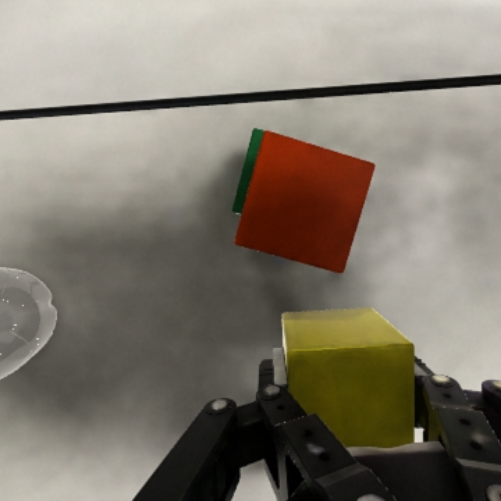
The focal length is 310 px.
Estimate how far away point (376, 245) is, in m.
0.24
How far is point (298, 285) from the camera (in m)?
0.23
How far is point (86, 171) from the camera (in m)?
0.22
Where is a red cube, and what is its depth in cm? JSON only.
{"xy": [320, 205], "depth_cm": 13.0}
